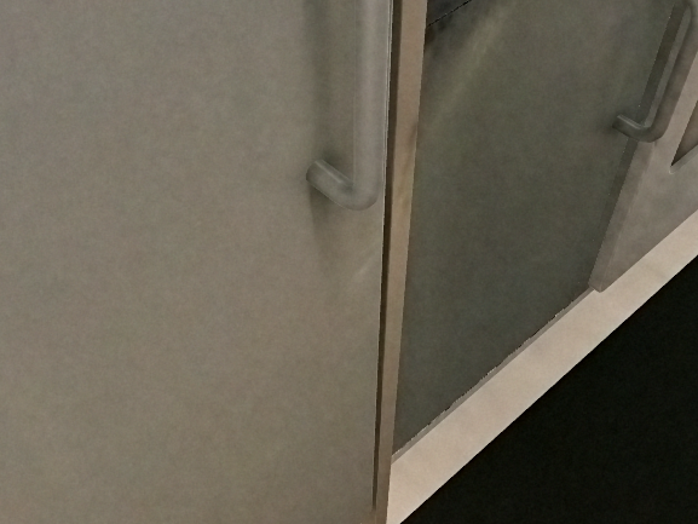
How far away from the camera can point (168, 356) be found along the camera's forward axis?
28.7 centimetres

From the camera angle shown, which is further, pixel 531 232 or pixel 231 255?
pixel 531 232

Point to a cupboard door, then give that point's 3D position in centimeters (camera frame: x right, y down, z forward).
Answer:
(560, 130), at (11.5, -7.1, 47.0)

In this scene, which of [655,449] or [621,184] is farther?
[621,184]

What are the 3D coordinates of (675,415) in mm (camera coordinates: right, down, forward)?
(260, 123, 673)

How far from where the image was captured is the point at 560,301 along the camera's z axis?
658 millimetres

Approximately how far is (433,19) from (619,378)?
0.456 metres

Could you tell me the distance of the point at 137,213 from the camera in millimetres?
237

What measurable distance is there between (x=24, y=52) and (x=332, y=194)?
0.384 feet

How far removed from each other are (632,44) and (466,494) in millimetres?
339

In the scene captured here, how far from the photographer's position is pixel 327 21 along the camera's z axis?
250 mm

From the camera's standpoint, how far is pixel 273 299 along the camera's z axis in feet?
1.032

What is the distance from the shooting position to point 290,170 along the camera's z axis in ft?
0.909

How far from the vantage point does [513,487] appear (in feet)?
2.074

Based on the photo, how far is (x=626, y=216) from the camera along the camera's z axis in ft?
1.993

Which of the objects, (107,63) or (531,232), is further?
(531,232)

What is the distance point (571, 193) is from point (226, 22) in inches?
14.14

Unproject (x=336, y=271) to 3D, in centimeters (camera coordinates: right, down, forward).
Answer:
(-0.5, 0.4, 33.7)
